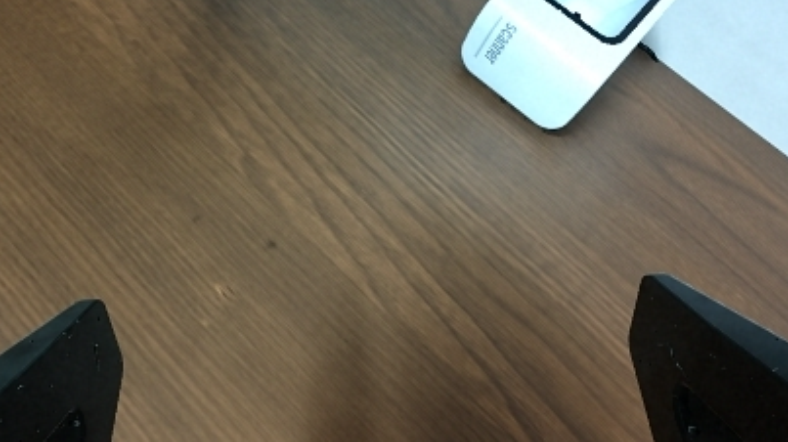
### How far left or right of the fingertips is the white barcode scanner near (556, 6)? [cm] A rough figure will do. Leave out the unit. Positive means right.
13

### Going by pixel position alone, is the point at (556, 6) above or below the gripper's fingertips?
above

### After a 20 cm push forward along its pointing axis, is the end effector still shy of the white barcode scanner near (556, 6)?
yes

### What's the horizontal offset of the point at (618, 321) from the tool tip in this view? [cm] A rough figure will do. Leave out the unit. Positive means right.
15

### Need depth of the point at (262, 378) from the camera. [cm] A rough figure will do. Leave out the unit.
30

